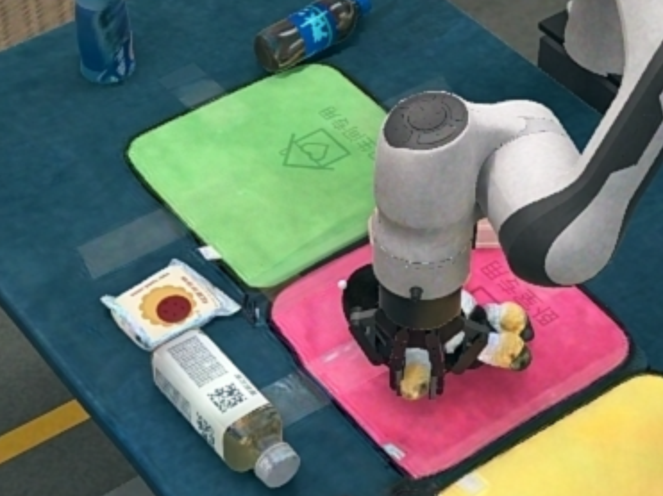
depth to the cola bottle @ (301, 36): 196cm
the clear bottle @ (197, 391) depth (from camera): 155cm
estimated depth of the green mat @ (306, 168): 186cm
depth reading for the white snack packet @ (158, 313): 168cm
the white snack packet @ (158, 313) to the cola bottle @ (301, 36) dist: 45cm
